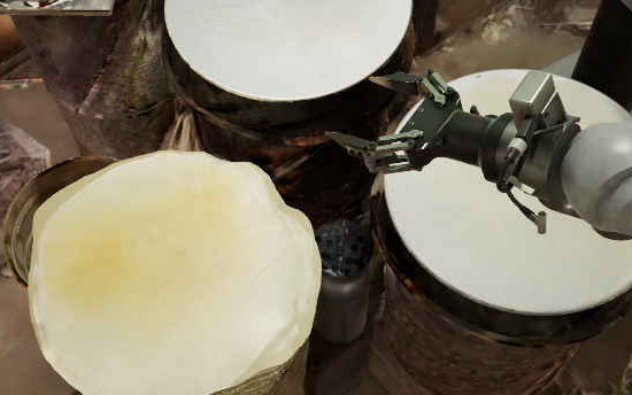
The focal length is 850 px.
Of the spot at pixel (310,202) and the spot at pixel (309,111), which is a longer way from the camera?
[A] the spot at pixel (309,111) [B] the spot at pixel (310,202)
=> B
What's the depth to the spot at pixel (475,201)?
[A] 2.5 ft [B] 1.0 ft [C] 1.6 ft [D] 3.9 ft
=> D
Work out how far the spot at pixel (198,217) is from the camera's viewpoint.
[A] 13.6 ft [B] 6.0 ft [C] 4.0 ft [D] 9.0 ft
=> C
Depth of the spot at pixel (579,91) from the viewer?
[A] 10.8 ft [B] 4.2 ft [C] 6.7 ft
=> B
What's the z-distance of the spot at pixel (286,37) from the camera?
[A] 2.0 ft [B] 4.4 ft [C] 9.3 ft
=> B
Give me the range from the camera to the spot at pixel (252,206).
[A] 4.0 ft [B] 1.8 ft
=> A
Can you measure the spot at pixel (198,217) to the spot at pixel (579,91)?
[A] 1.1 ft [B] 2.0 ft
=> B
